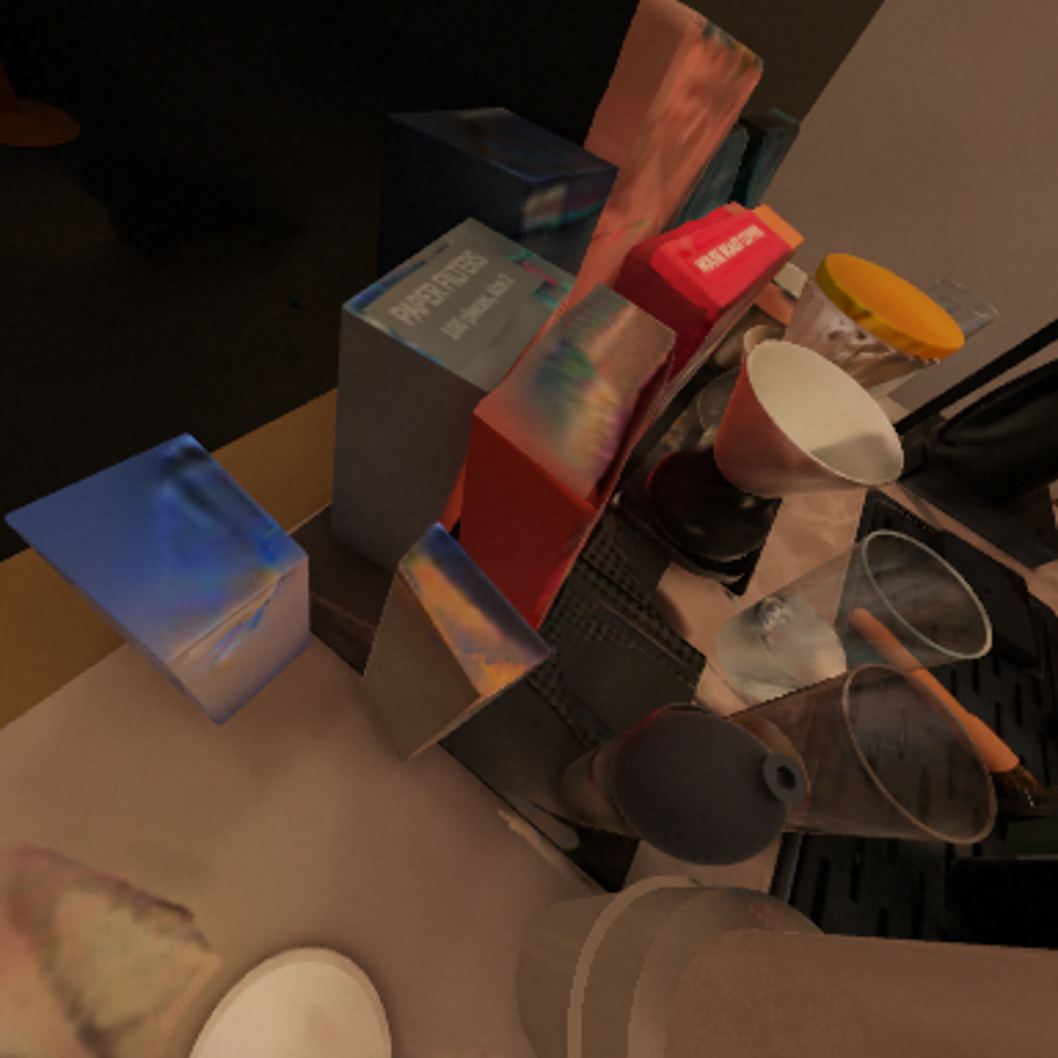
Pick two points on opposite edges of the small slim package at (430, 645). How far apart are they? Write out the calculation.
Real size ≈ 4.4 cm
Edge pixels: (388, 590), (479, 709)
Size in the image = √((479 − 388)² + (709 − 590)²) = 150 px
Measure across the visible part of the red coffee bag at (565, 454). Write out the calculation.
Real size ≈ 4.4 cm
Edge pixels: (477, 407), (616, 482)
Size in the image = √((616 − 477)² + (482 − 407)²) = 158 px
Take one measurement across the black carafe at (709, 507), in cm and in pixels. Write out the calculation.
Real size ≈ 8.7 cm
Edge pixels: (658, 463), (756, 548)
Size in the image = √((756 − 658)² + (548 − 463)²) = 130 px
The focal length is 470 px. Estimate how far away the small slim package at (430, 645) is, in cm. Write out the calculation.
Depth = focal length × real size / size in the image = 470 × 4.4 / 150 = 13.8 cm
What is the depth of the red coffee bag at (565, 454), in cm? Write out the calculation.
Depth = focal length × real size / size in the image = 470 × 4.4 / 158 = 13.1 cm
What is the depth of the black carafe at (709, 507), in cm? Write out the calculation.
Depth = focal length × real size / size in the image = 470 × 8.7 / 130 = 31.5 cm
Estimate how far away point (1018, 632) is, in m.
0.38
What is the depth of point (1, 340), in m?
1.26
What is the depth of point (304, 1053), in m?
0.17
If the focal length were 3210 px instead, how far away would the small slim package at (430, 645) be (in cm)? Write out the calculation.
Depth = focal length × real size / size in the image = 3210 × 4.4 / 150 = 94.2 cm
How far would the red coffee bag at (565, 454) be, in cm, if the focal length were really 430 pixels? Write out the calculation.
Depth = focal length × real size / size in the image = 430 × 4.4 / 158 = 12.0 cm
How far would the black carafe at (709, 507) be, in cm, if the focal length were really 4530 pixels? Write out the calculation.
Depth = focal length × real size / size in the image = 4530 × 8.7 / 130 = 303.2 cm
